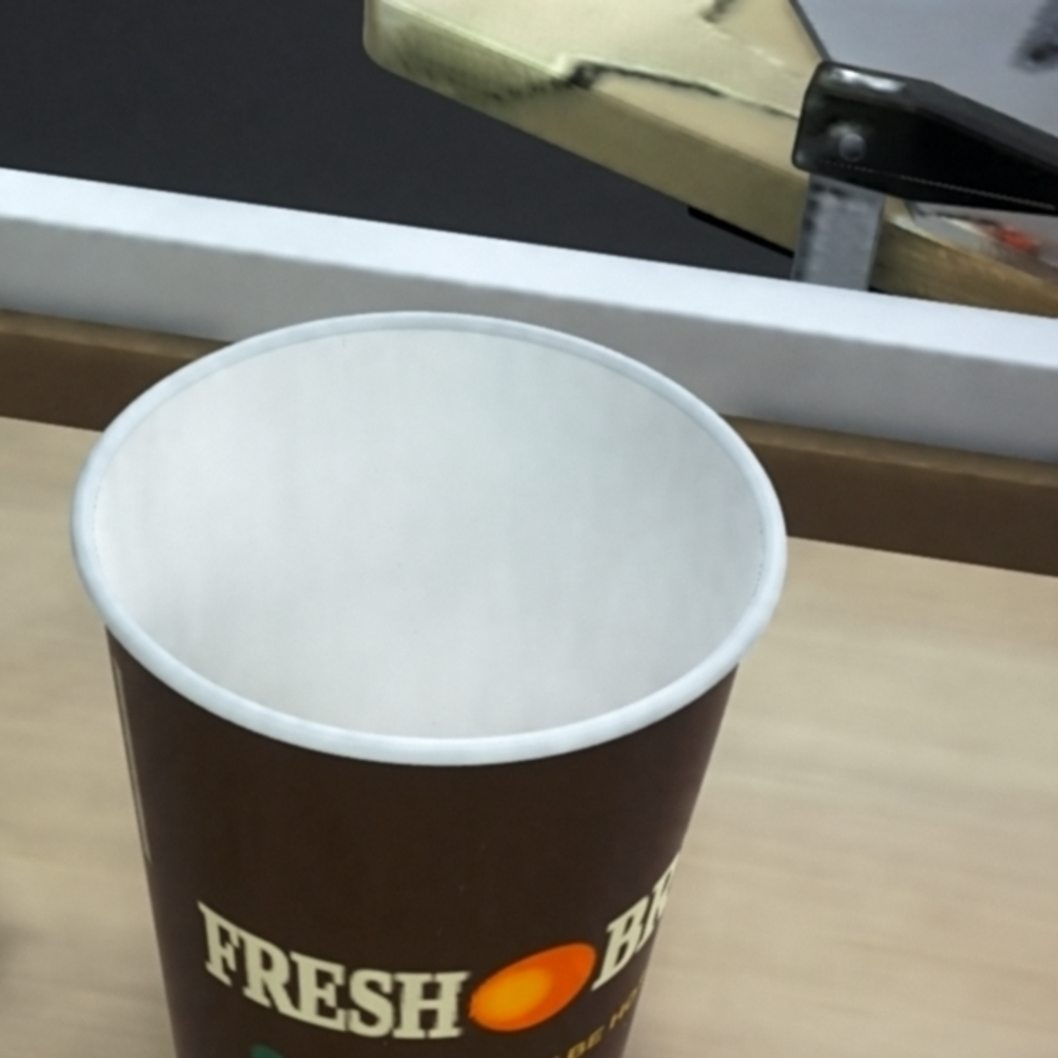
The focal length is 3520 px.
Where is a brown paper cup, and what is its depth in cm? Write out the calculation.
Position in the image: (378, 981)
Endpoints: (140, 838), (721, 722)
Size in the image = sqrt((721 - 140)^2 + (838 - 722)^2) = 592 px
True size: about 7.6 cm
Depth = focal length * true size / size in the image = 3520 * 7.6 / 592 = 45.2 cm
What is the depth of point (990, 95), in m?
0.91
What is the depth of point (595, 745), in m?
0.42
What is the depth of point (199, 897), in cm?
44.8
